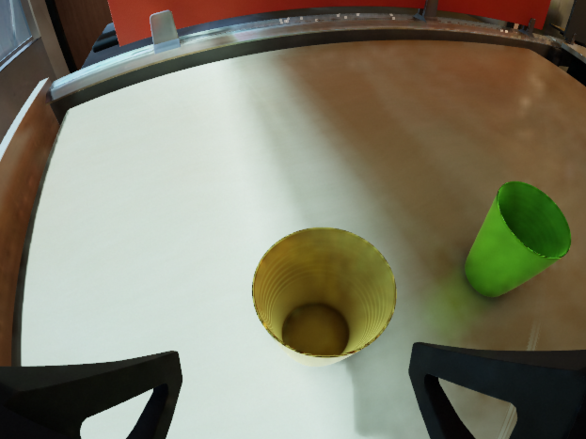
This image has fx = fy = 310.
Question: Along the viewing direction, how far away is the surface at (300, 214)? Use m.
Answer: Maybe 0.298 metres.

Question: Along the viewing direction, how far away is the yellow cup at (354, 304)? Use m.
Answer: Maybe 0.209 metres.

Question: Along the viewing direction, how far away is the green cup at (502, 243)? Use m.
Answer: Maybe 0.186 metres.

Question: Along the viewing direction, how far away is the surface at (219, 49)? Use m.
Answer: Maybe 0.545 metres.

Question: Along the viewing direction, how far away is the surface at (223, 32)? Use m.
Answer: Maybe 0.550 metres.

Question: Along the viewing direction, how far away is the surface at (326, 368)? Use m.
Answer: Maybe 0.207 metres.

